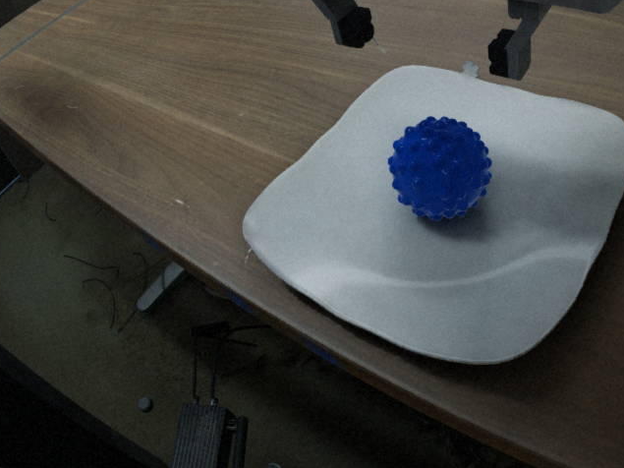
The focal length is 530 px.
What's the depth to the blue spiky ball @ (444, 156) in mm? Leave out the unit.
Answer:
282
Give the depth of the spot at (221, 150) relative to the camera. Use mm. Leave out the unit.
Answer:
431
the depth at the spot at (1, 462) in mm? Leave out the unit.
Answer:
680
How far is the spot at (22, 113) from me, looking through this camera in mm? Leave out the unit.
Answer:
600
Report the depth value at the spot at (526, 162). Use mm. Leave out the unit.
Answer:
325
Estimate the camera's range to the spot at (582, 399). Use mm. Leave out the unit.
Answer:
228
